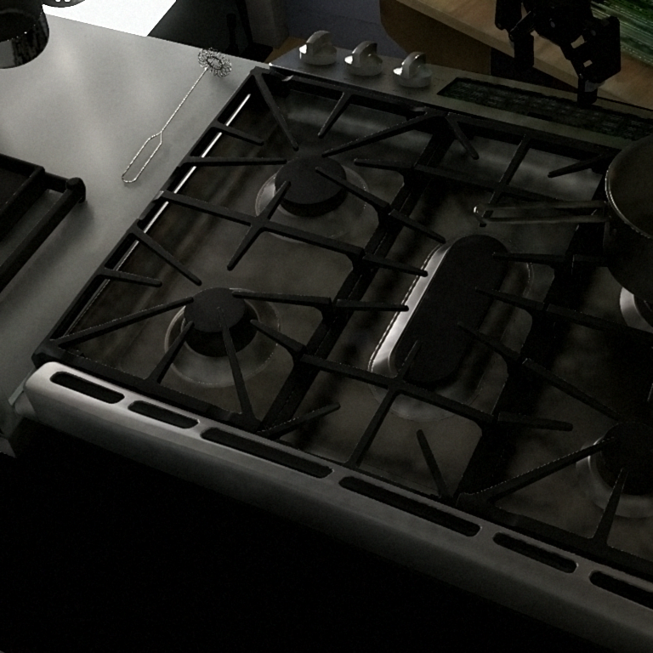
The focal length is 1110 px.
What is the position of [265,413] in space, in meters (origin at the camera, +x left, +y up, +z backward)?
(0.066, -0.095, -1.209)

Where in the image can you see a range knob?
[422,76]

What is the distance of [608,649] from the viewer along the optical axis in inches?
38.30

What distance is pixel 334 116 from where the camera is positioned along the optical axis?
1388 millimetres

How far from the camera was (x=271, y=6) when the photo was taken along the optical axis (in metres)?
2.895

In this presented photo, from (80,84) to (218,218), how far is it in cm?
32.5

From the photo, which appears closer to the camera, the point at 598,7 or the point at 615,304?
the point at 615,304

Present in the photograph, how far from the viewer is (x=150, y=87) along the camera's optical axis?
153.1 centimetres

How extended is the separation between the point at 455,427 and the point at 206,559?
1.052 feet

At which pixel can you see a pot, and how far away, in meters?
[632, 193], 1.202 meters

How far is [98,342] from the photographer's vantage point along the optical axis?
4.162 feet

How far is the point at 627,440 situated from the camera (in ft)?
3.586

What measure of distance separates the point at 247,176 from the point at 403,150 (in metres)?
0.207

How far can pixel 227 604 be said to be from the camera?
133.3cm

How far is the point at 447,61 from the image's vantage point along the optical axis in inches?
68.71

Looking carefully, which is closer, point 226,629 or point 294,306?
point 294,306

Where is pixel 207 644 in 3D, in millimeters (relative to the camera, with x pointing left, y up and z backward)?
(161, -430, -1499)

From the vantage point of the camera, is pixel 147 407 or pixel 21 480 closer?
pixel 147 407

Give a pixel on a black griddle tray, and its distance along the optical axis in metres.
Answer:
[23, 178], 1.402 metres

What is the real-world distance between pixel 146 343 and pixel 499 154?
1.643ft
